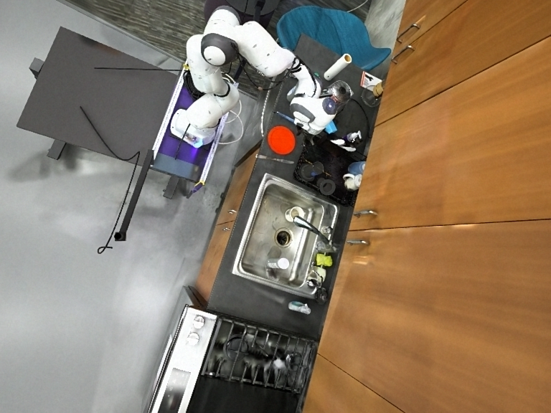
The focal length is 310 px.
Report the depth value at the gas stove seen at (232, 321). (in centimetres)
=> about 141 centimeters
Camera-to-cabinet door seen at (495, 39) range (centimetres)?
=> about 86 centimeters
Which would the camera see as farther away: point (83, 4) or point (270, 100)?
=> point (83, 4)
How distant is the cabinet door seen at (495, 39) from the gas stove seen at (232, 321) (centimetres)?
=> about 139 centimeters
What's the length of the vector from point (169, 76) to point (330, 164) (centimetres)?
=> about 98 centimeters
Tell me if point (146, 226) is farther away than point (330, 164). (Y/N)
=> Y
